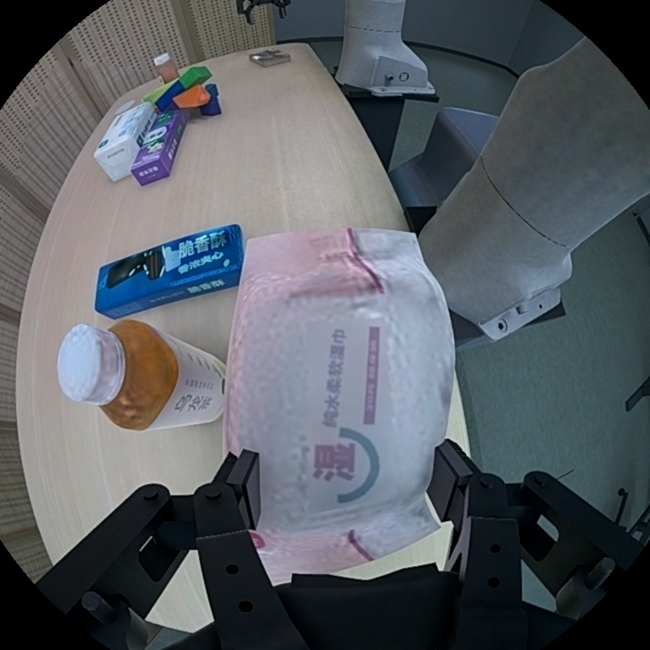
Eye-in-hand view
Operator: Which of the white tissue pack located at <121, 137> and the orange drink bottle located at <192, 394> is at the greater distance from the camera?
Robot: white tissue pack
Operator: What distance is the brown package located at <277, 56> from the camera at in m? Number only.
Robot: 0.444
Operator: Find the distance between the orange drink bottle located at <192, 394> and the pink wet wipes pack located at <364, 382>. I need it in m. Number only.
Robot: 0.121
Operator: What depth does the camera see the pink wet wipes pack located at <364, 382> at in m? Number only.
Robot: 0.092
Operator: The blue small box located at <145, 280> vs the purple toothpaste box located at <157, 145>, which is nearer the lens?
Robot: blue small box
